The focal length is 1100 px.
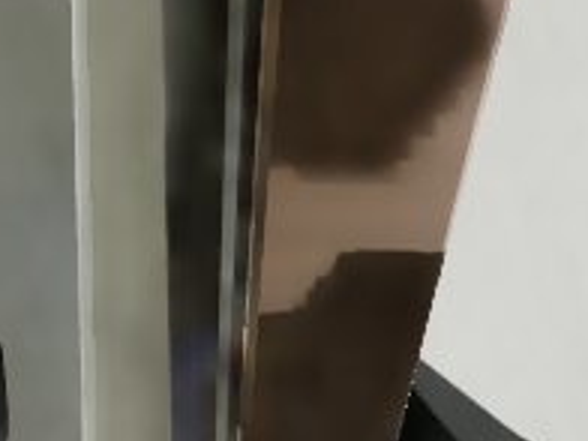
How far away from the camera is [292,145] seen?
0.06 meters

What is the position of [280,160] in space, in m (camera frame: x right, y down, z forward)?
(-0.001, -0.003, 0.062)

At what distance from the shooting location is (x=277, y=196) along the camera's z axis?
0.210ft

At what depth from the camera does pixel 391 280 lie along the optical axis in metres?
0.07

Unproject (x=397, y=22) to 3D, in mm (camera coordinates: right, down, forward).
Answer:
(5, -10, 55)

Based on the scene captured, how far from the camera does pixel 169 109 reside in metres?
0.09

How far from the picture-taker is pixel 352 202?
65 millimetres

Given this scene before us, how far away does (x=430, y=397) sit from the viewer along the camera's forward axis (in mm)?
125

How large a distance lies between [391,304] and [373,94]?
0.061 feet

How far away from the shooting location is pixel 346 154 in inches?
2.43

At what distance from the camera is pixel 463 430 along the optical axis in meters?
0.12

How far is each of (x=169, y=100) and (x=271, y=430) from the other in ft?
0.09

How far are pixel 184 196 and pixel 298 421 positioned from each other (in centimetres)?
2.2

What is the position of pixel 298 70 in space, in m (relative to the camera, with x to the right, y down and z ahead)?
(0.000, -0.008, 0.057)

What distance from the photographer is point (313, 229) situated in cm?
6.6
